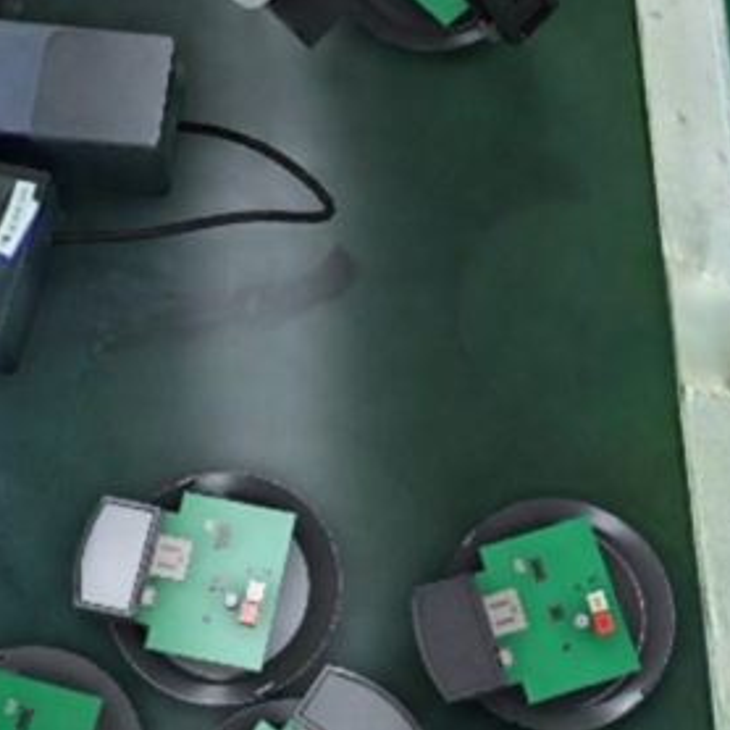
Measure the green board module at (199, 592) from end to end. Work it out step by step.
Actual size: about 9.4 cm
Opposite edges: (93, 614), (338, 565)
Apparent size = sqrt((338 - 93)^2 + (614 - 565)^2) = 250 px
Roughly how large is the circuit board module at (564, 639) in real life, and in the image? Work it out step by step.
Actual size: about 8.9 cm
Opposite edges: (466, 538), (632, 710)
Apparent size = sqrt((632 - 466)^2 + (710 - 538)^2) = 239 px
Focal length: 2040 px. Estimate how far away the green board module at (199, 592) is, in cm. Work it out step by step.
Distance = focal length * actual size / apparent size = 2040 * 9.4 / 250 = 76.7 cm
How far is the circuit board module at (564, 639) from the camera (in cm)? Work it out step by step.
Distance = focal length * actual size / apparent size = 2040 * 8.9 / 239 = 76.0 cm
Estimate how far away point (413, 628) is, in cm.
77.6
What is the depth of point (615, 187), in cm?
86.8
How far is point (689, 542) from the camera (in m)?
0.796
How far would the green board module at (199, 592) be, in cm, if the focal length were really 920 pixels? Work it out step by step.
Distance = focal length * actual size / apparent size = 920 * 9.4 / 250 = 34.6 cm
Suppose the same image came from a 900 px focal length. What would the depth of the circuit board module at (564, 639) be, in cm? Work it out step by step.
Distance = focal length * actual size / apparent size = 900 * 8.9 / 239 = 33.5 cm
